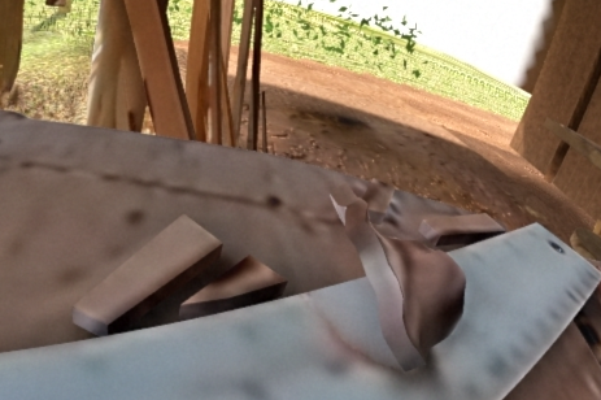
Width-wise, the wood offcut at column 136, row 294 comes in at 1 centimetre.
